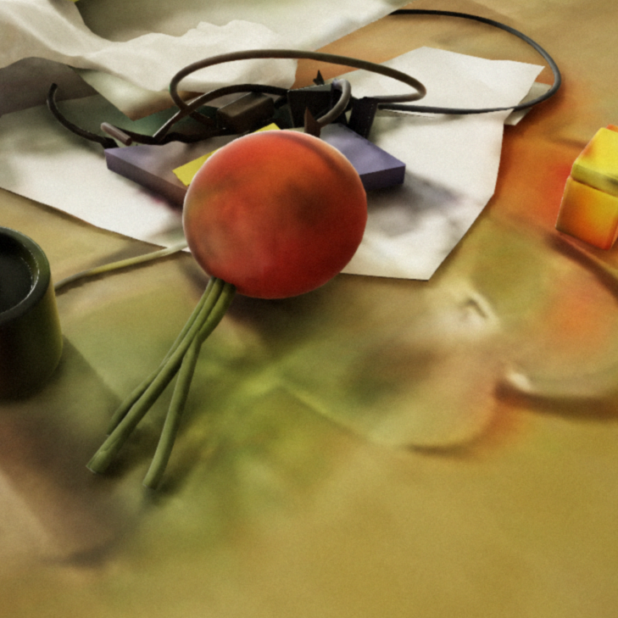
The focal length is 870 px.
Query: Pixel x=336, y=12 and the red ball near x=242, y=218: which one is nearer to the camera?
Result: the red ball near x=242, y=218
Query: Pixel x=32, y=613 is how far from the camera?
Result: 0.309 m
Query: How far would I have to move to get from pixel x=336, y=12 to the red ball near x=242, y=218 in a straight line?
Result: 0.242 m
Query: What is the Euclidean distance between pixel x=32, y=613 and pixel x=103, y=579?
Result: 0.025 m
